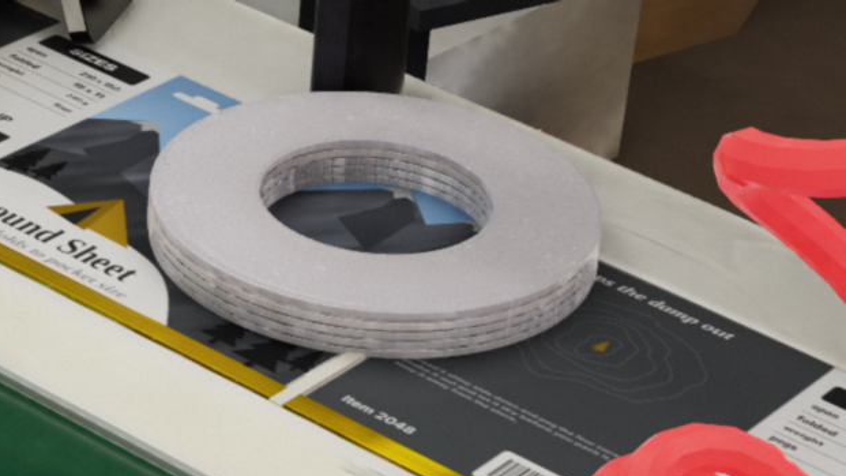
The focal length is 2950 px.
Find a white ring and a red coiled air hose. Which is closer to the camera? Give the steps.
White ring: at (522, 229), depth ~ 128.7 cm
Red coiled air hose: at (653, 469), depth ~ 46.5 cm
Compare the depths: 46.5 < 128.7
Answer: red coiled air hose
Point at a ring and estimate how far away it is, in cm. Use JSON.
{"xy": [544, 318], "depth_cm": 125.4}
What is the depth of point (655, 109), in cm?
307.6
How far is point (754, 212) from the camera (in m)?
0.438
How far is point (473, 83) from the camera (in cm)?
271.1
